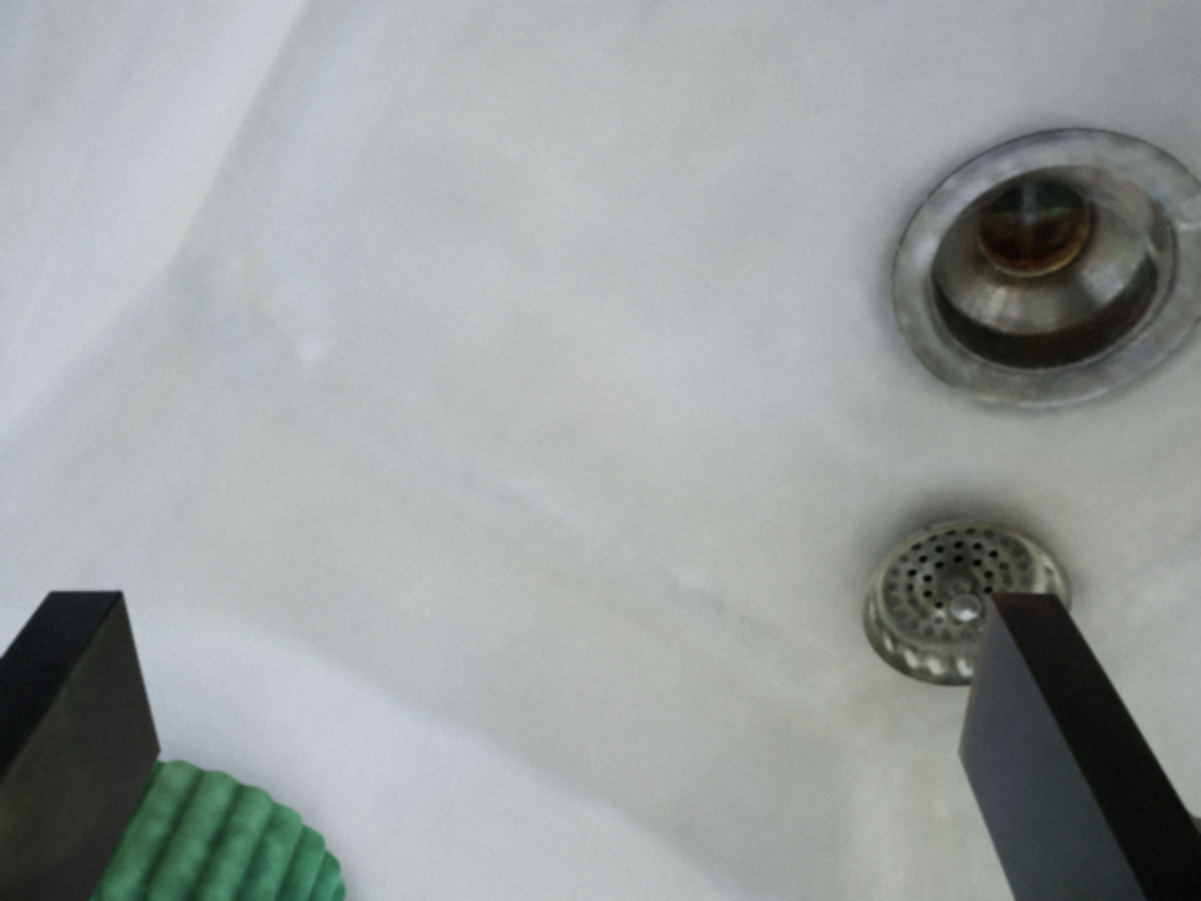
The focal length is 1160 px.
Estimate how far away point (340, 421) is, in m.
0.475
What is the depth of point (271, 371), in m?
0.468
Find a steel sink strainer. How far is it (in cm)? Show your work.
Pixel: (967, 577)
Endpoints: (878, 655), (1038, 538)
Size in the image = √((1038 - 878)² + (655 - 538)²) = 198 px
Actual size ≈ 8.2 cm
Depth = focal length × actual size / size in the image = 1160 × 8.2 / 198 = 48.0 cm
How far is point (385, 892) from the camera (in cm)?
36.9
